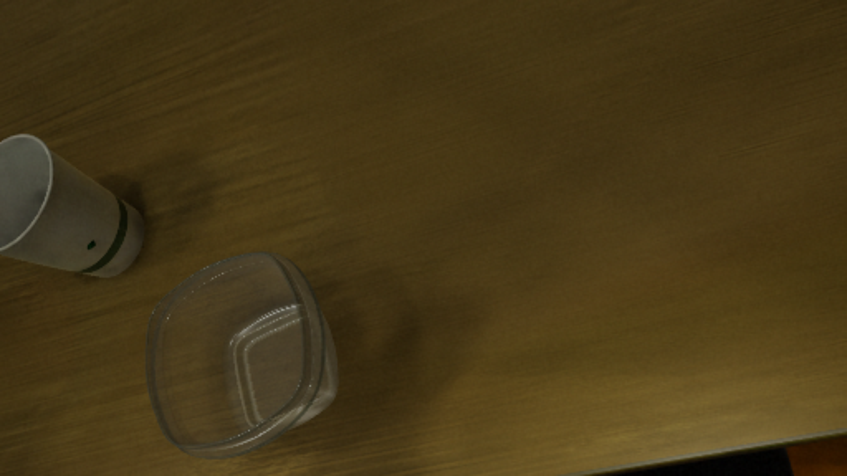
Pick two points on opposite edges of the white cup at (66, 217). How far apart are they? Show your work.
Physical size ≈ 7.3 cm
Edge pixels: (55, 267), (77, 168)
Size in pixels = sqrt((77 - 55)^2 + (267 - 168)^2) = 101 px
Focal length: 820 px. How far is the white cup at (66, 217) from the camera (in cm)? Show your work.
Distance = focal length * physical size / size in pixels = 820 * 7.3 / 101 = 59.3 cm
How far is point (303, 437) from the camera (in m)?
0.534
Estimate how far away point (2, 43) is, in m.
0.809
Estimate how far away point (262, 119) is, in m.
0.639
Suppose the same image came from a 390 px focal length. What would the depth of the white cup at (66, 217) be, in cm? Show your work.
Distance = focal length * physical size / size in pixels = 390 * 7.3 / 101 = 28.2 cm
